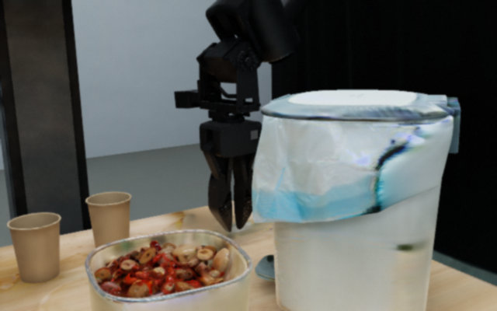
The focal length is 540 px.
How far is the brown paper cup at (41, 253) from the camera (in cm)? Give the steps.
Actual size: about 10.2 cm
Endpoints: (32, 213), (48, 280)
Apparent size = sqrt((48 - 32)^2 + (280 - 213)^2) = 69 px
Depth = focal length * actual size / apparent size = 540 * 10.2 / 69 = 79.8 cm
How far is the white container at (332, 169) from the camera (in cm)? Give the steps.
Actual size: about 20.5 cm
Endpoints: (254, 169), (443, 169)
Apparent size = 443 - 254 = 189 px
Depth = focal length * actual size / apparent size = 540 * 20.5 / 189 = 58.6 cm
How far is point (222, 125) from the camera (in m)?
0.791
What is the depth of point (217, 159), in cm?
81.2
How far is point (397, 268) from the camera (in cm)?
59.9
